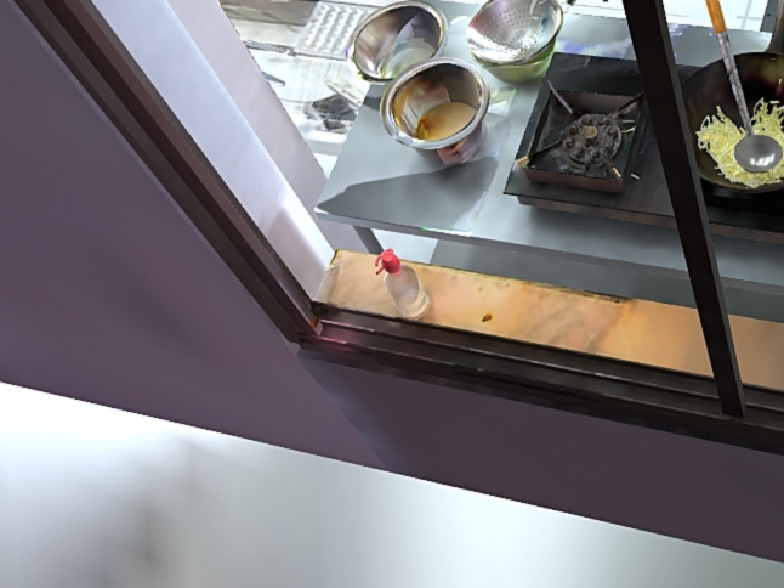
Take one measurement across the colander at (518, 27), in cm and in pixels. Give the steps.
True size ≈ 24.2 cm
Opposite edges: (468, 27), (561, 27)
Size in the image = 561 - 468 = 93 px
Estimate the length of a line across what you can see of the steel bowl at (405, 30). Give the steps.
True size ≈ 27.6 cm
Opposite edges: (348, 67), (441, 13)
Size in the image = √((441 - 348)² + (67 - 13)²) = 108 px
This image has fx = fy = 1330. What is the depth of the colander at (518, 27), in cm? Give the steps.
Distance = focal length × true size / size in the image = 1330 × 24.2 / 93 = 346.1 cm
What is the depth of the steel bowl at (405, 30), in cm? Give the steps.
Distance = focal length × true size / size in the image = 1330 × 27.6 / 108 = 339.9 cm
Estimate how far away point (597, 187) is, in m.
2.99
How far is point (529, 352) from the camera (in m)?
2.93
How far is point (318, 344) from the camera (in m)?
3.07
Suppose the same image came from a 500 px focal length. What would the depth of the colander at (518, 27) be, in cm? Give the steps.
Distance = focal length × true size / size in the image = 500 × 24.2 / 93 = 130.1 cm
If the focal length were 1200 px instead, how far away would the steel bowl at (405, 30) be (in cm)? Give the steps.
Distance = focal length × true size / size in the image = 1200 × 27.6 / 108 = 306.7 cm
